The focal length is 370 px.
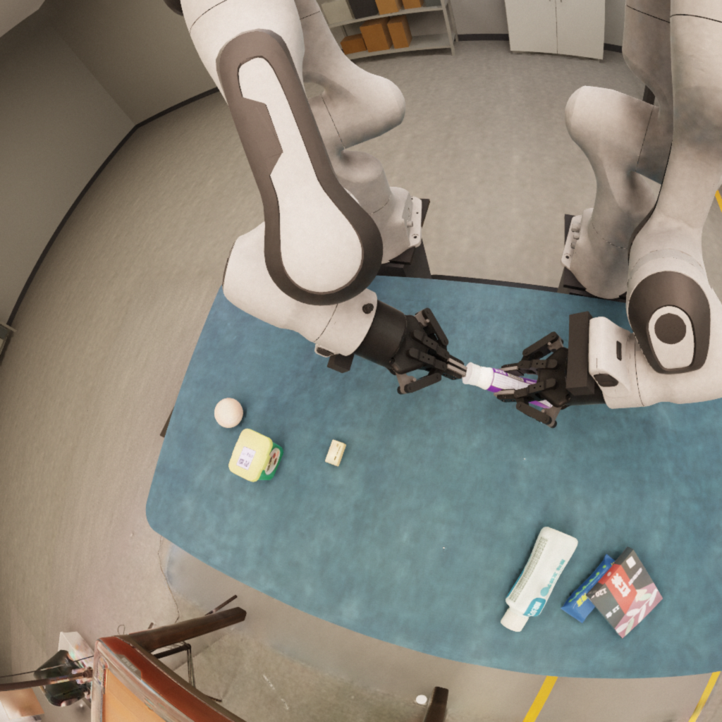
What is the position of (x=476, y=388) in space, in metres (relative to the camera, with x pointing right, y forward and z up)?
(0.206, 0.630, -0.050)

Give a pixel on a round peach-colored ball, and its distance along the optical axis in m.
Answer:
(230, 415), 0.707 m

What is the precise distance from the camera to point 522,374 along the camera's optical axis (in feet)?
1.631

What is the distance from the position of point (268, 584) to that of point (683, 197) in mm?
861

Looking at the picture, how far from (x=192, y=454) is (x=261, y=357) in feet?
0.914

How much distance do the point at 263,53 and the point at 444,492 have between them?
0.630 m

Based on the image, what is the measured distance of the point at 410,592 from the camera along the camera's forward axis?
525 millimetres

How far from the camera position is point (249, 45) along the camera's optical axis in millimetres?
203

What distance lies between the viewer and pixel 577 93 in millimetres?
352

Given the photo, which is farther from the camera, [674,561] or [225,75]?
[674,561]

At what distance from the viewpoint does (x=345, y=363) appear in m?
0.496

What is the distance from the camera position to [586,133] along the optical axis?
37.2 cm

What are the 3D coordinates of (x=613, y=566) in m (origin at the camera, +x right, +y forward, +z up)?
(0.389, 0.405, -0.316)

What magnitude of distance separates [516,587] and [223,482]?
59.5cm

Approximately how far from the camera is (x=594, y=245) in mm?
541

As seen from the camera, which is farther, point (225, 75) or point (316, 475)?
point (316, 475)

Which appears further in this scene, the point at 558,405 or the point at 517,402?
the point at 517,402

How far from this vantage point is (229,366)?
0.818 meters

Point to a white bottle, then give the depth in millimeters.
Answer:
(552, 550), 434 millimeters
